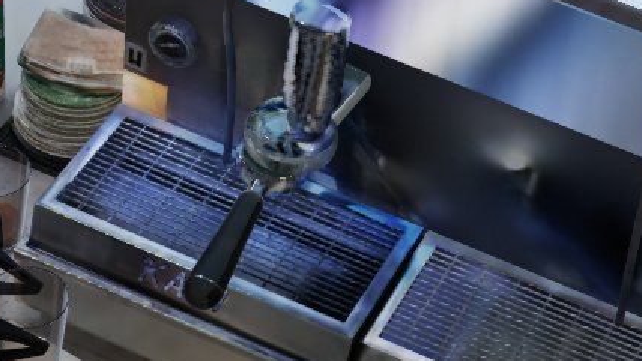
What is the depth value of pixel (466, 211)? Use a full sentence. The camera sees pixel (466, 211) at a depth of 211 cm.
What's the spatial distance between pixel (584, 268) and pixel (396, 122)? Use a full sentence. As the crow flies, pixel (584, 268) to pixel (396, 122) is 23 cm.
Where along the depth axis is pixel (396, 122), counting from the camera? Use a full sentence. Pixel (396, 122) is at a depth of 208 cm.
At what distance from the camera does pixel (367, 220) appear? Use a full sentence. The distance between the camera and pixel (367, 220) comes out to 217 cm.
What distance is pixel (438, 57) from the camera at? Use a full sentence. Pixel (438, 57) is at a depth of 200 cm.
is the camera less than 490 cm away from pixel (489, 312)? yes
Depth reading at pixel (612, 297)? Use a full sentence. In this image, the depth of pixel (612, 297) is roughly 209 cm.
